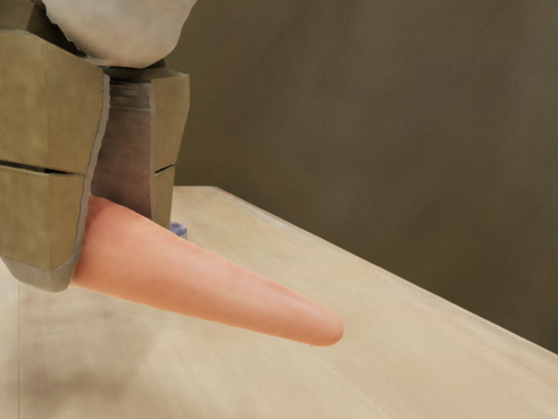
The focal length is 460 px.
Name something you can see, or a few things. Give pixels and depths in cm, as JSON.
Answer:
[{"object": "orange tapered cylinder", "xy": [229, 295], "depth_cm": 16.7}]

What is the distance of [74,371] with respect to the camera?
23.2 centimetres

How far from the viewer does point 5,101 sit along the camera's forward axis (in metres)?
0.154

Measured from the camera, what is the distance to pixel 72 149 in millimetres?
162

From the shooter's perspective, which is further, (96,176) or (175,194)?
(175,194)

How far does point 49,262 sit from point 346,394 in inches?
6.05

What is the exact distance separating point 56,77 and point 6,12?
32 mm

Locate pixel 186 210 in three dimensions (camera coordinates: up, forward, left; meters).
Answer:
(-0.002, 0.606, 0.122)

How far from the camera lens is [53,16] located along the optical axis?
152 millimetres

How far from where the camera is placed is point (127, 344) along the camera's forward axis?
0.262 m

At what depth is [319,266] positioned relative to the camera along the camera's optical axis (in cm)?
42.6

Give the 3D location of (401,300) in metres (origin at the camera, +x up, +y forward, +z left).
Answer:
(-0.071, 0.362, -0.096)

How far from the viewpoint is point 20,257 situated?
0.172 m

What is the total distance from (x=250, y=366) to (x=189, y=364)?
0.033 metres

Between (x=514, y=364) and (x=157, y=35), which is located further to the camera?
(x=514, y=364)

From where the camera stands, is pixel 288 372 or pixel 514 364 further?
pixel 514 364

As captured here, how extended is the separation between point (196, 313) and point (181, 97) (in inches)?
3.83

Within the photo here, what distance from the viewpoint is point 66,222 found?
0.168 metres
